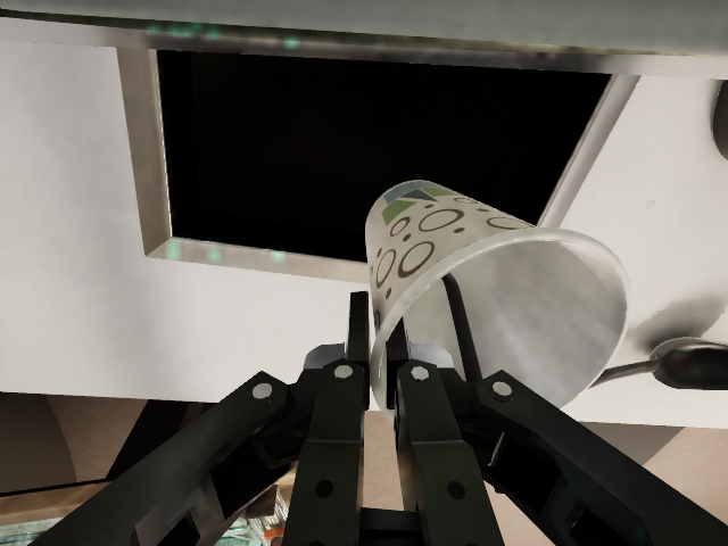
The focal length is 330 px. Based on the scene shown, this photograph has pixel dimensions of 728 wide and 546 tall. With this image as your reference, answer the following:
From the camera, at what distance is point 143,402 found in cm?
152.0

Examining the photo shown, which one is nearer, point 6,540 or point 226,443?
point 226,443

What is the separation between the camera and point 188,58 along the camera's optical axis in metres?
0.21

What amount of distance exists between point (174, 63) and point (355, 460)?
232 mm

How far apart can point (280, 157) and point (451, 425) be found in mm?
378

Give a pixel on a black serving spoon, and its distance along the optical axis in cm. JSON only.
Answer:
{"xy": [701, 371], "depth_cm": 33.1}

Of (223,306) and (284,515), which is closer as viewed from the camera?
(223,306)

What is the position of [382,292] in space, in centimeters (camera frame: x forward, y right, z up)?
(11.7, 0.7, -0.7)

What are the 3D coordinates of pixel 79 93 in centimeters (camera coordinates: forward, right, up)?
(17.8, -15.2, 9.6)

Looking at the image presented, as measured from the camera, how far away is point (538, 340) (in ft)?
0.47

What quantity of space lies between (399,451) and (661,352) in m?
0.36

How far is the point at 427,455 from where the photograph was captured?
0.06 m

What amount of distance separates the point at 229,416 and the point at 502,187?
48.5 centimetres

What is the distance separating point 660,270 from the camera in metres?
0.28

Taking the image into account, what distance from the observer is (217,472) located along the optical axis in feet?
0.27

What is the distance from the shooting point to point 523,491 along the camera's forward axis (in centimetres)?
8.1

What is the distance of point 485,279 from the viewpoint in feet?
0.59

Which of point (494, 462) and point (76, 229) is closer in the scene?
point (494, 462)
